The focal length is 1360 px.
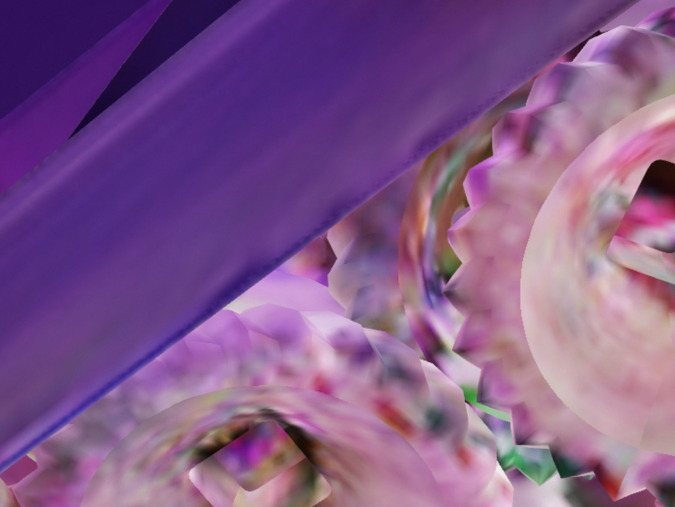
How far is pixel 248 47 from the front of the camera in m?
0.11

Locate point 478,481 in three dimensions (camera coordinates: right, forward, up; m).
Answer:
(0.017, 0.164, -0.027)

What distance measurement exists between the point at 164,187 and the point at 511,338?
58 millimetres

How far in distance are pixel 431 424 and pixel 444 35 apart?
0.207 ft

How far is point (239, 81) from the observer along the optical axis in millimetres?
110

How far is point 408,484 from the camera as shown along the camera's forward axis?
0.17 metres

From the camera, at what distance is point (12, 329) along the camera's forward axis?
117mm

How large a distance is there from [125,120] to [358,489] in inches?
3.09

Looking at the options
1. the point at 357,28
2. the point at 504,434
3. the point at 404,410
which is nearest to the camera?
the point at 357,28

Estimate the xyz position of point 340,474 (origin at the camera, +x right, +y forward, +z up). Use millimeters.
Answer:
(0, 180, -29)

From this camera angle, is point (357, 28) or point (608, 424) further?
point (608, 424)

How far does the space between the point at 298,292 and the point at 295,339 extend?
0.03 meters

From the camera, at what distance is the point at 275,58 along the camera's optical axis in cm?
11.0

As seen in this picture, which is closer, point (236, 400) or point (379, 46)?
point (379, 46)

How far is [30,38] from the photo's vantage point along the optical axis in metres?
0.34

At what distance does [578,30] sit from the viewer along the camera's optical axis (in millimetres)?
111

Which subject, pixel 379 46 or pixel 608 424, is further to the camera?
pixel 608 424

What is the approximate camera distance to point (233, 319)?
0.16 m

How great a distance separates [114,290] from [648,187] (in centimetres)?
9.7

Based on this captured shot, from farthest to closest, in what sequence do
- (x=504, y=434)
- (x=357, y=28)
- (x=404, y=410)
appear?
(x=504, y=434), (x=404, y=410), (x=357, y=28)

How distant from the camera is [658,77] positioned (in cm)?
14.7

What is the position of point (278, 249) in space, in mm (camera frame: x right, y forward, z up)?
(-5, 116, 0)
